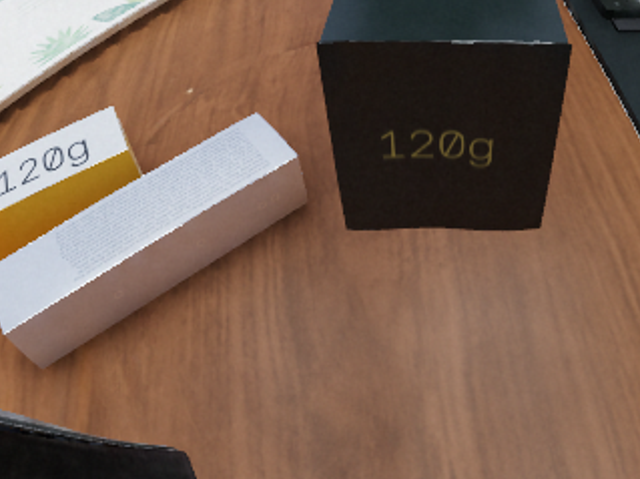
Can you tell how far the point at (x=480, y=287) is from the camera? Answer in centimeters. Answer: The distance from the camera to the point at (x=480, y=287) is 27.0 centimeters.
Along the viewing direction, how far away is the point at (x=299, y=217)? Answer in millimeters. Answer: Measured from the camera, the point at (x=299, y=217) is 311 millimeters away.
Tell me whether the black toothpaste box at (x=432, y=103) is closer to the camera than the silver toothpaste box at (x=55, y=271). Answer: yes
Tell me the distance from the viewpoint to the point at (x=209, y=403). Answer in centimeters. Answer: The depth of the point at (x=209, y=403) is 25.5 centimeters.
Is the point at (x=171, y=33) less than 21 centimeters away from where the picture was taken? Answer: no
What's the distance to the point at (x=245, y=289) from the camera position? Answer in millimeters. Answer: The range from the camera to the point at (x=245, y=289) is 289 millimeters.
